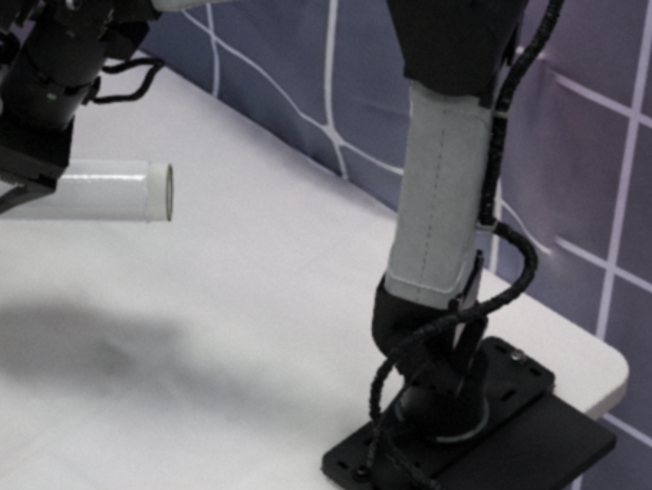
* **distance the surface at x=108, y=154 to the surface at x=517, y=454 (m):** 0.5
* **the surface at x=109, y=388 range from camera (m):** 2.0
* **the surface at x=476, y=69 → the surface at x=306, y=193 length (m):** 0.5
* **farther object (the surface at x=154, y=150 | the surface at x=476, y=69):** surface at x=154, y=150
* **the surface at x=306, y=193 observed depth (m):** 2.2
